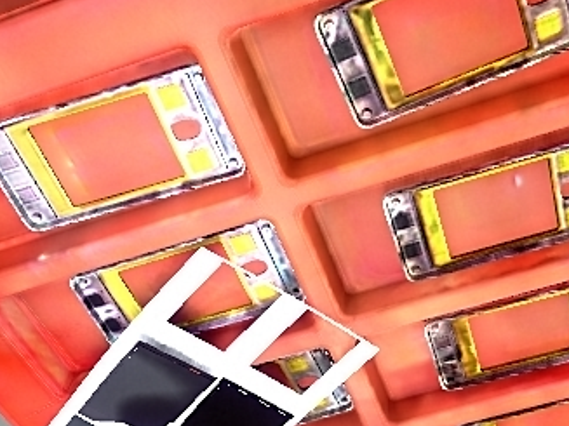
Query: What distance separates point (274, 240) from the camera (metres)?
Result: 0.291
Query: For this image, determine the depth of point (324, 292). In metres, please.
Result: 0.291
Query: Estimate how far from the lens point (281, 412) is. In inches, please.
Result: 12.8
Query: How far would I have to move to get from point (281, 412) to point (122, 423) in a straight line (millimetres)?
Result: 75
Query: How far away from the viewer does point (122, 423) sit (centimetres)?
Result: 32.8
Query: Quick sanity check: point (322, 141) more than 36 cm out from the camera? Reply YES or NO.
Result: NO.
